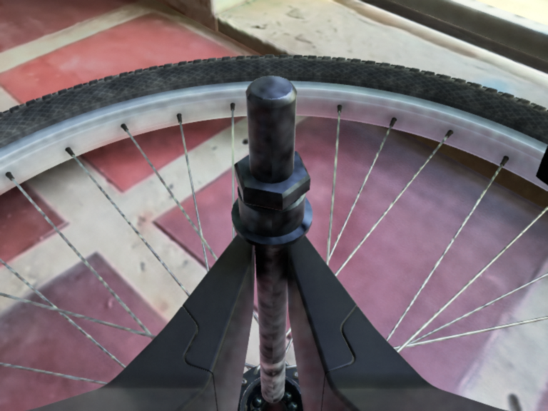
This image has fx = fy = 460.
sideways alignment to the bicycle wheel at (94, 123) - Left by 0.142 metres
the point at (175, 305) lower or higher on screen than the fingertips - Lower
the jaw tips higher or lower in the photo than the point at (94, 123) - Lower
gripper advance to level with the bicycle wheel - 0.243 metres
